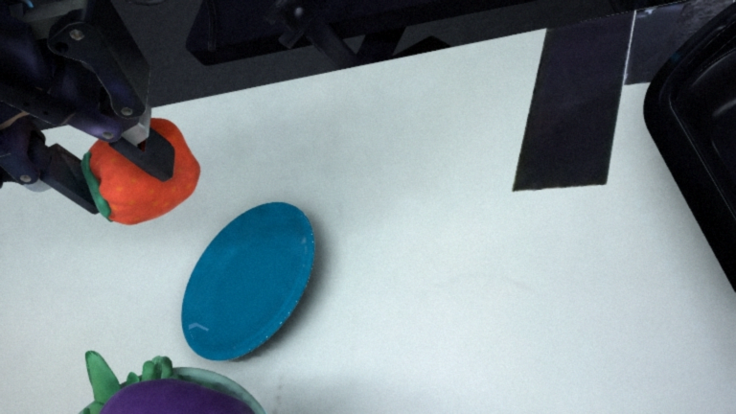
The camera sees the blue plate near (242, 275) at a depth of 0.57 meters.
The segment joining the blue plate near (242, 275) and the red toy near (118, 199) has a length of 0.12 meters.
The distance from the camera to point (311, 363) comes out to 0.51 meters.
Along the camera's viewing axis, point (264, 319) is 0.54 meters out.
